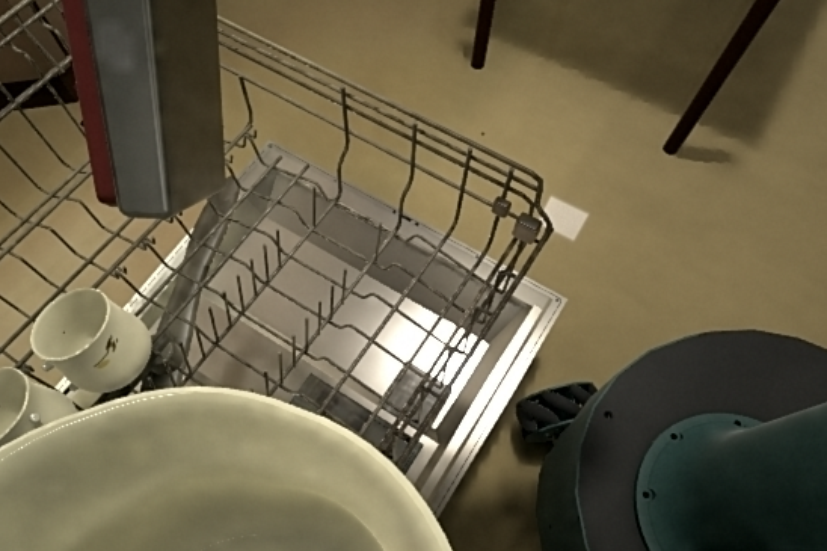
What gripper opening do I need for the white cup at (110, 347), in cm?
About 8.7 centimeters.
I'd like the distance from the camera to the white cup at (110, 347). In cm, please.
About 42.1 centimeters.
